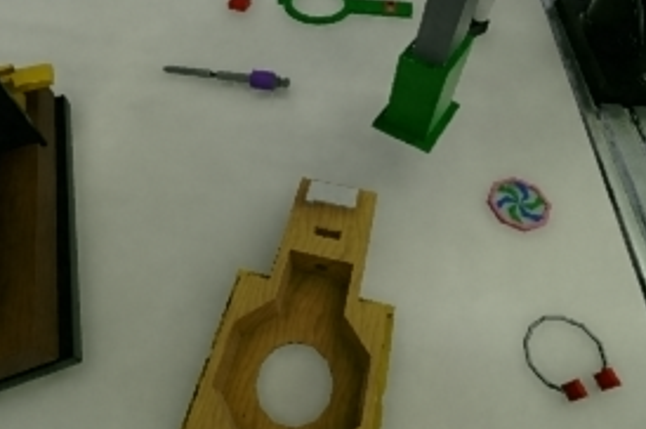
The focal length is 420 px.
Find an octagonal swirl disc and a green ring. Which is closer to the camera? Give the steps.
Octagonal swirl disc: at (529, 206), depth ≈ 33.6 cm
Green ring: at (350, 5), depth ≈ 49.9 cm
Comparison: 33.6 < 49.9
Closer: octagonal swirl disc
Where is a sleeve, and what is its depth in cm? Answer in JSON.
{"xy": [425, 104], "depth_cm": 27.2}
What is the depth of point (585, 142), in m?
0.384
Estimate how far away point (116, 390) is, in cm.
25.6
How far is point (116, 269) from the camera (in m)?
0.302
